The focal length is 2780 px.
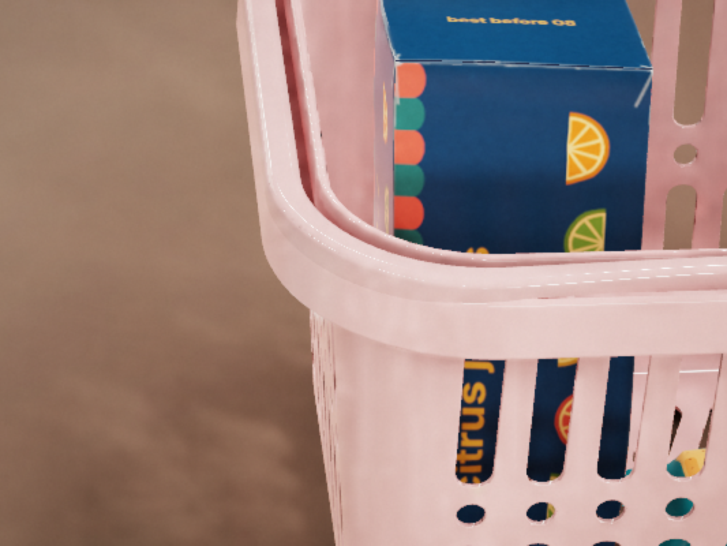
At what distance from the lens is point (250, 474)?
2.624 ft

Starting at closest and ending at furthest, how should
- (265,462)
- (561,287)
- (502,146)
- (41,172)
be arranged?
(561,287) → (502,146) → (265,462) → (41,172)

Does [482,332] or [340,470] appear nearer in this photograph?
[482,332]

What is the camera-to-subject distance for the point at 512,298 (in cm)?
61.0

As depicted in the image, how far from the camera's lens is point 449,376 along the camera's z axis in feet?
2.097

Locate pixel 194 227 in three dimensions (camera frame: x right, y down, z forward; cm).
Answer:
(-5.6, -1.5, 91.1)

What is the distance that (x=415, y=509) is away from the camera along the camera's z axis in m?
0.665

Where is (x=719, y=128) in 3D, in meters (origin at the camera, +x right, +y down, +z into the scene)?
(0.103, -0.042, 0.807)

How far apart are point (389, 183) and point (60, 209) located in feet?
0.900

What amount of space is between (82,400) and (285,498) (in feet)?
0.251

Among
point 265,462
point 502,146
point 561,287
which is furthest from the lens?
point 265,462

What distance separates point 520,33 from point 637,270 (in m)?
0.073

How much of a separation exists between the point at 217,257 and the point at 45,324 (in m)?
0.066

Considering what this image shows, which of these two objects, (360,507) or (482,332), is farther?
(360,507)

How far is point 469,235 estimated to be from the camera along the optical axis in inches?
26.16

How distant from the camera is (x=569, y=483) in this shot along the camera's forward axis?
2.168ft

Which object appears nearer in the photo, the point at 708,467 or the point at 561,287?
the point at 561,287

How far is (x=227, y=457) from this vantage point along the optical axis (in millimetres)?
806

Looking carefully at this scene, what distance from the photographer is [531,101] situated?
64.6cm

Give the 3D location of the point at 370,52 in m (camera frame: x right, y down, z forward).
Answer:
(0.002, -0.062, 0.783)

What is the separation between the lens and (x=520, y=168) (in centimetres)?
65.5

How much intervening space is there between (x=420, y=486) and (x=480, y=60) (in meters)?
0.102

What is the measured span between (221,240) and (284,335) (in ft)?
0.190
